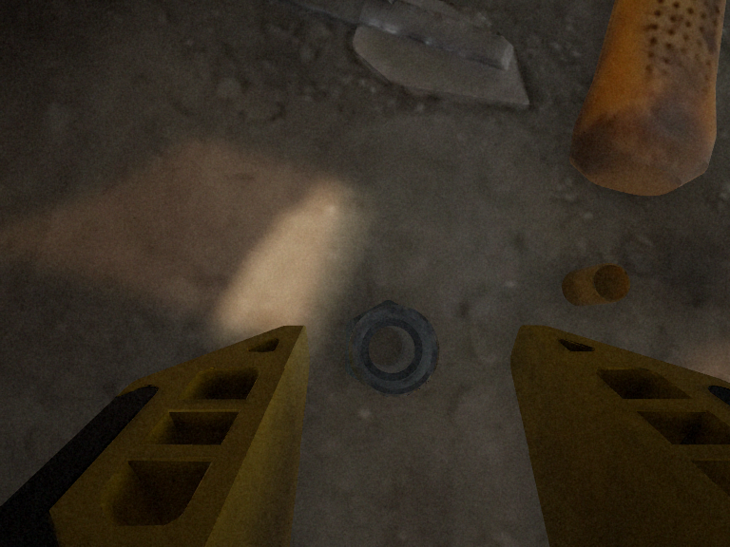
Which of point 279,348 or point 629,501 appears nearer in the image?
point 629,501

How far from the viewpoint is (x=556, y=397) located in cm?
8.2

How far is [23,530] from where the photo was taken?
0.045 metres

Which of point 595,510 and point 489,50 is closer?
point 595,510

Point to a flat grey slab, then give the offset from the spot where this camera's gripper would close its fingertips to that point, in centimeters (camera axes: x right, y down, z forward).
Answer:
(391,42), offset (-0.2, -9.3, 4.0)

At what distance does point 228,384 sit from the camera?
80 mm

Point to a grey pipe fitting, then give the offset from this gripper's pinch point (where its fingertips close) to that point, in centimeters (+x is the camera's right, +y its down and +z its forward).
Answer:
(414, 364), offset (0.1, 0.6, 0.4)

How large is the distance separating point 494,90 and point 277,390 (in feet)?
0.397

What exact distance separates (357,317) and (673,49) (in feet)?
0.379

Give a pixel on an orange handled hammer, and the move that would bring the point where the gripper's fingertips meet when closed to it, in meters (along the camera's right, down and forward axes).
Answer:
(623, 127), offset (0.059, -0.056, 0.014)

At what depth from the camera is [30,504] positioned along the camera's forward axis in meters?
0.048

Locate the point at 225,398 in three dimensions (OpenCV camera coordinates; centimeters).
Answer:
(-2.7, 2.4, 8.3)

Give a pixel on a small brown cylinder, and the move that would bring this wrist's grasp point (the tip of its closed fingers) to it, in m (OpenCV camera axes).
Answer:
[618,286], offset (0.063, -0.013, 0.022)

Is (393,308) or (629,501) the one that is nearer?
(629,501)

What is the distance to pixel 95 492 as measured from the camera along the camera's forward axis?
50mm

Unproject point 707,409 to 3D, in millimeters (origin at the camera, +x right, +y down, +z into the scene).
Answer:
(52, 21, 65)

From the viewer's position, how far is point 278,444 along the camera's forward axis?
7.5 cm

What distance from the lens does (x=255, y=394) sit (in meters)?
0.069

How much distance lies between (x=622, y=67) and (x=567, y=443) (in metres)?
0.105

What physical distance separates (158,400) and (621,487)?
0.234ft

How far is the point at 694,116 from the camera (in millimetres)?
117
